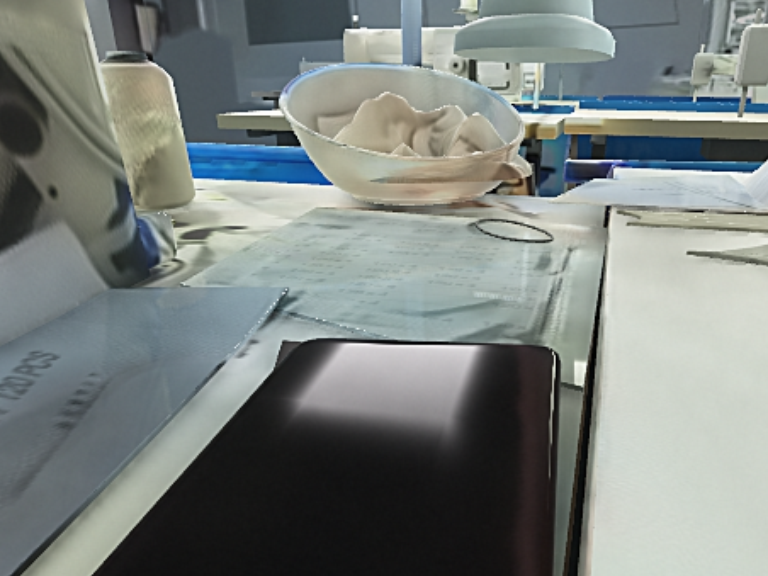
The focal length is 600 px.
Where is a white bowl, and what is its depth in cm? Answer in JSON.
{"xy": [310, 116], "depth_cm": 47.2}
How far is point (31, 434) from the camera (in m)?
0.15
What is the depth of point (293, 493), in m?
0.12
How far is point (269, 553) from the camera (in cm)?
10.2
